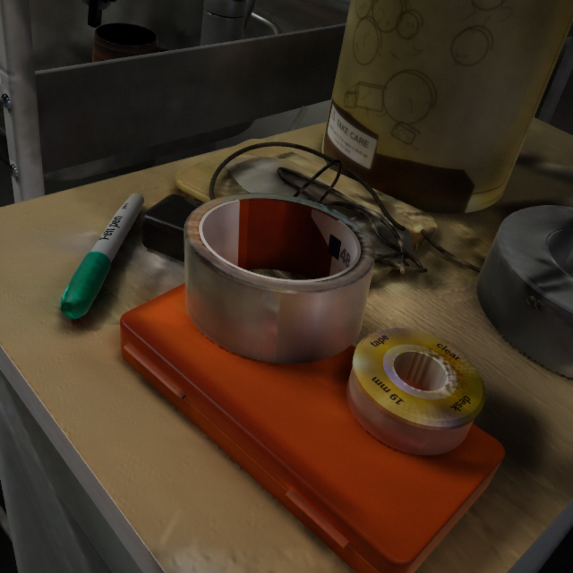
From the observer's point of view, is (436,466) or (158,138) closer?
(436,466)

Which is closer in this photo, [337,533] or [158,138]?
[337,533]

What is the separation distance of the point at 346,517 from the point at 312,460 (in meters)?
0.032

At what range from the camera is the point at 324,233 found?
0.388 metres

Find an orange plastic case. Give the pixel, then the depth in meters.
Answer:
(397,526), 0.284 meters

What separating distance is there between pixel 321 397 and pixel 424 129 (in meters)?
0.270

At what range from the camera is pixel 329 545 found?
0.984ft

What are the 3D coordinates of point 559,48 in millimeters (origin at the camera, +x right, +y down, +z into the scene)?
(211, -184, 507)

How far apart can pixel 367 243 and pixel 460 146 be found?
0.663ft

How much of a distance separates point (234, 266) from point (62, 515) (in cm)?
28.4

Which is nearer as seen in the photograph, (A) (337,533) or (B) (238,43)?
(A) (337,533)

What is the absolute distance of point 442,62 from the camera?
48.2 centimetres

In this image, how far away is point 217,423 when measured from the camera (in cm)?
32.7

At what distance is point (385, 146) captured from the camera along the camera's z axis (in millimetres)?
535

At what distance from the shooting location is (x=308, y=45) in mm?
726

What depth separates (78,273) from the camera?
1.312 ft

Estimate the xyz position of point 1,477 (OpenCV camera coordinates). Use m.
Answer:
(-0.271, 0.182, 0.621)

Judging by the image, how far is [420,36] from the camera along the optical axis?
0.478 m

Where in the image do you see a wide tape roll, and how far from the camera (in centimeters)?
[288, 335], 33.7 centimeters

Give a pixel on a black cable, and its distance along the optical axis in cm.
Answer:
(421, 269), 46.7 cm
